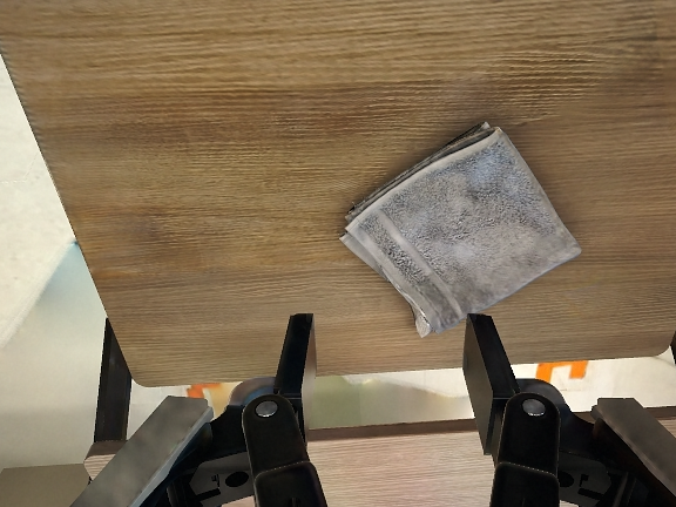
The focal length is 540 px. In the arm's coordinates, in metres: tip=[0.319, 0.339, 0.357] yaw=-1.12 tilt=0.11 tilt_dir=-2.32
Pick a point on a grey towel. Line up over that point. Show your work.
Grey towel: pixel (437, 220)
Spot straight below the gripper: (356, 67)
Error right in the image: about 0.073 m
Error up in the image: about -0.131 m
Image right, in the arm's axes = (cos(yaw), sin(yaw)) = (cos(-1.12), sin(-1.12)) = (0.436, -0.900)
Image up, in the arm's axes = (-sin(yaw), cos(yaw)) = (0.900, 0.436)
Move = error right * image right + error up * image up = 0.073 * (0.436, -0.900) + (-0.131) * (0.900, 0.436) = (-0.086, -0.123) m
New position = tip + move = (0.319, 0.339) + (-0.086, -0.123) = (0.233, 0.216) m
Length of the move = sqrt((-0.086)^2 + (-0.123)^2) = 0.150 m
Lined up before the move (within 0.02 m)? 0.150 >= 0.02, so no
